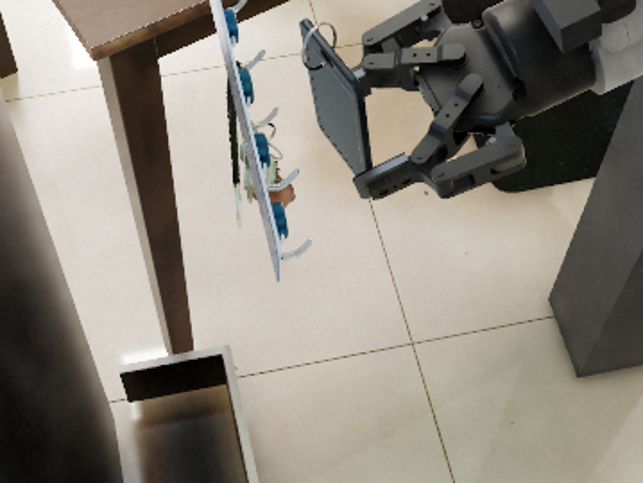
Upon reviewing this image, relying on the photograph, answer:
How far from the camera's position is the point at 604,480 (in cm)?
161.7

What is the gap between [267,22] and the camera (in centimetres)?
207.7

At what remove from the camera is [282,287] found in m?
1.779

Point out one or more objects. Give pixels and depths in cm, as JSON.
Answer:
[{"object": "black badge holder", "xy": [342, 117], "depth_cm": 70.9}]

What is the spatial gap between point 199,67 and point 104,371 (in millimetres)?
609

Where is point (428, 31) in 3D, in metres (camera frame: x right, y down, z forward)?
(0.072, -0.140, 0.766)

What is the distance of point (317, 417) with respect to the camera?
1660mm

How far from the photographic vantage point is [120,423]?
64.91 inches

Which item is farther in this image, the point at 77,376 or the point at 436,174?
the point at 77,376

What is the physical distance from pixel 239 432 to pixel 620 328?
55.0 centimetres

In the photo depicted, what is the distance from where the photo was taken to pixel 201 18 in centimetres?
112.9

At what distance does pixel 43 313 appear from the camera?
100.0cm

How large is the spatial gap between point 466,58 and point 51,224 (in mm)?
1219

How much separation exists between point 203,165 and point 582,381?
27.98 inches

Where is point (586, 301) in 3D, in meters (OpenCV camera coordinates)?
(0.376, 0.085, 1.611)

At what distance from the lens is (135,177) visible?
4.138ft
